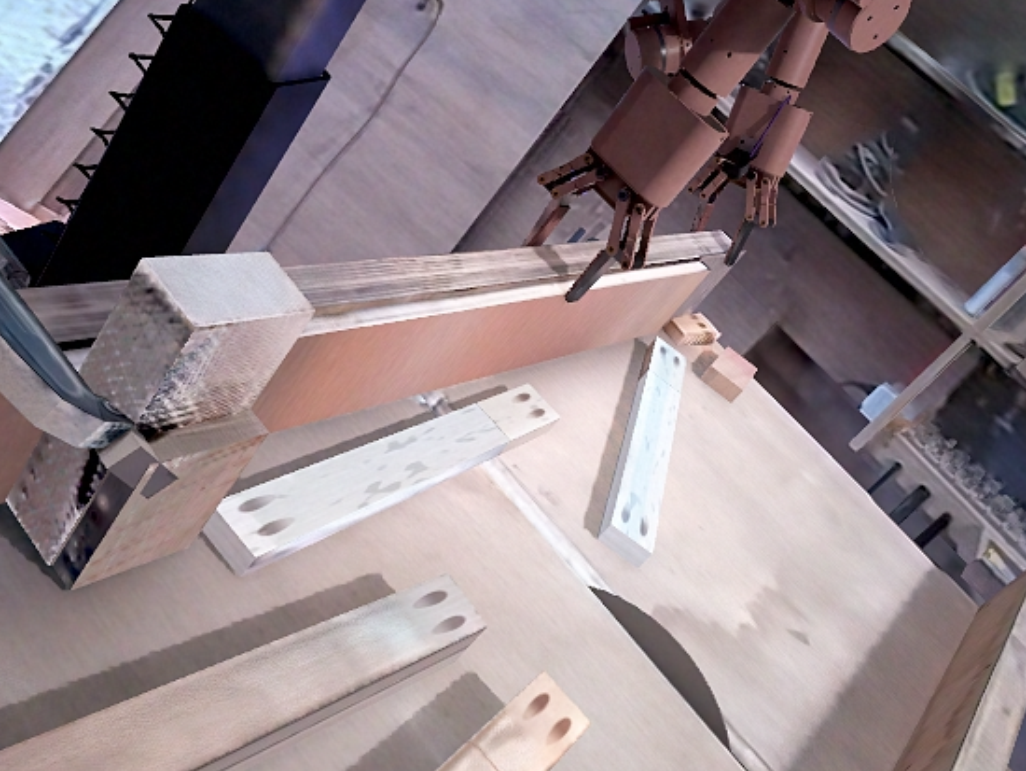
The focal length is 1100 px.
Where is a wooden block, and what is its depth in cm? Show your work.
Pixel: (211, 372)
Edges: (68, 587), (257, 252)
Size in the image = sqrt((257 - 68)^2 + (587 - 252)^2) = 385 px
Actual size: about 19.9 cm
Depth = focal length * actual size / size in the image = 1100 * 19.9 / 385 = 56.9 cm
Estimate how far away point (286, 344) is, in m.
0.57
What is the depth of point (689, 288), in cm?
125.7
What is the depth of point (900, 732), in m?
0.96
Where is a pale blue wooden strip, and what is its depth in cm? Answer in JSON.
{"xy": [655, 413], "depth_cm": 109.2}
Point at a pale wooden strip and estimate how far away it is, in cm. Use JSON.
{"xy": [256, 540], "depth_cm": 64.9}
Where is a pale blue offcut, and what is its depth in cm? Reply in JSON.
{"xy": [674, 363], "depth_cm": 121.3}
